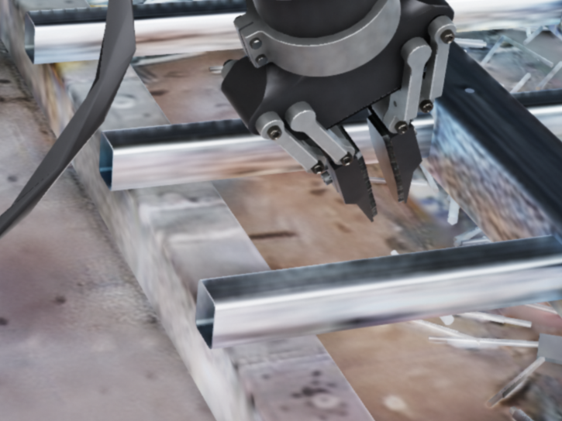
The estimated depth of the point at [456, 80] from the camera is 83 cm.
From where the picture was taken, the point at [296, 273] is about 69 cm away.
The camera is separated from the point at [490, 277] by 71 cm.
